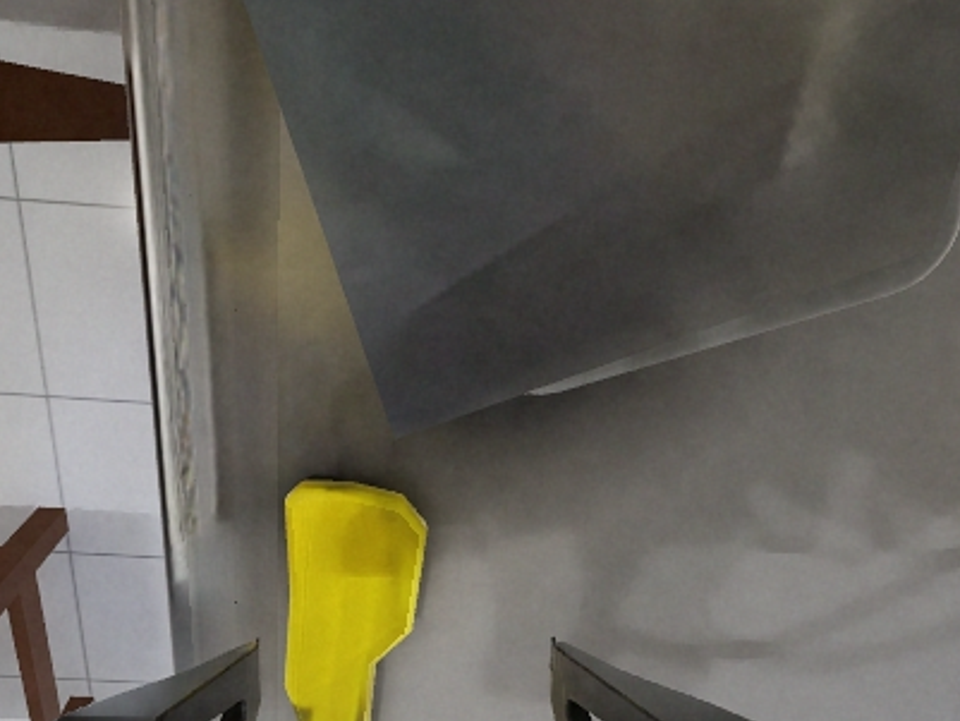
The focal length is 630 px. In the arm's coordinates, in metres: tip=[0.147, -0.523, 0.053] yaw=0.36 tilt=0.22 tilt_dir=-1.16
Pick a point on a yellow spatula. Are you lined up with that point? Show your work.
Yellow spatula: pixel (341, 559)
Spot straight below the gripper: (401, 569)
Offset right in the image ≈ -0.021 m
Offset up in the image ≈ 0.005 m
Image right, in the arm's axes = (cos(yaw), sin(yaw)) = (cos(0.36), sin(0.36)) = (0.936, 0.352)
Image up, in the arm's axes = (-sin(yaw), cos(yaw)) = (-0.352, 0.936)
Move = offset right × image right + offset up × image up = -0.021 × (0.936, 0.352) + 0.005 × (-0.352, 0.936) = (-0.021, -0.003) m
Goal = tip + move = (0.147, -0.523) + (-0.021, -0.003) = (0.126, -0.526) m
Length of the move = √((-0.021)² + (-0.003)²) = 0.021 m
Lined up (within 0.02 m)? 0.021 ≥ 0.02, so no
